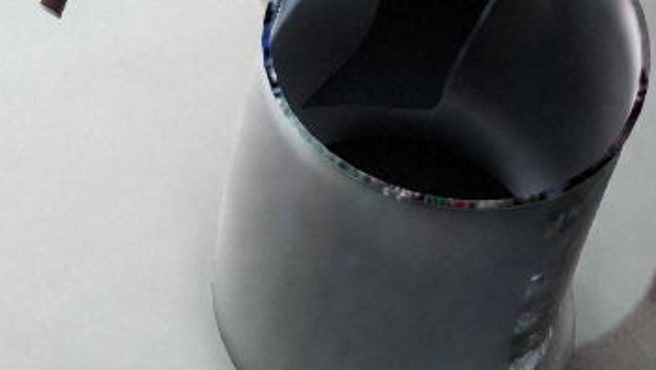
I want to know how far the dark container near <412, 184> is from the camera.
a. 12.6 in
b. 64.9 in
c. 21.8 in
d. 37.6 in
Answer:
a. 12.6 in
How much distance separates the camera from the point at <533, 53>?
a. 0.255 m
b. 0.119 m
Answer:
a. 0.255 m
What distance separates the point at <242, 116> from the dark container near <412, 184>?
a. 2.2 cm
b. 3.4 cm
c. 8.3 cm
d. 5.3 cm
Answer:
c. 8.3 cm
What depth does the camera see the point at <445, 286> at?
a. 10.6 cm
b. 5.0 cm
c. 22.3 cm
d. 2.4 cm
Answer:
c. 22.3 cm
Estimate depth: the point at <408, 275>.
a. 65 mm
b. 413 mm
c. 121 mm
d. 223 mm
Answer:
d. 223 mm
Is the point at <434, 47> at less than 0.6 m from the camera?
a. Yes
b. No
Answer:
a. Yes
